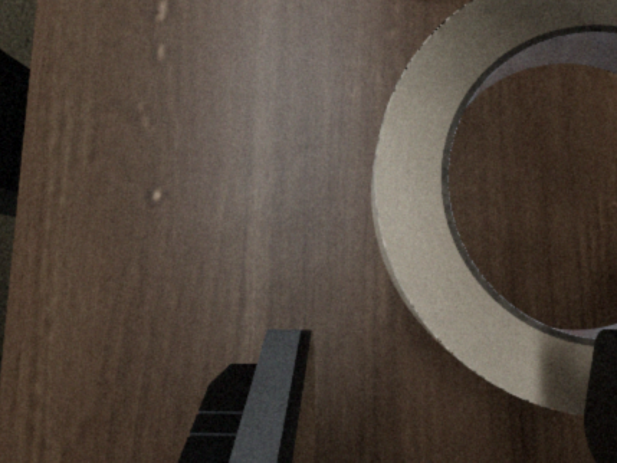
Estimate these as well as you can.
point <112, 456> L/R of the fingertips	Left.
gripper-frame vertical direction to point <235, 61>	Up.
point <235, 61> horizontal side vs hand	Left.
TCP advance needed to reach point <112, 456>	0.13 m.
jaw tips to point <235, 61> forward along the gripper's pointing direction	0.21 m.
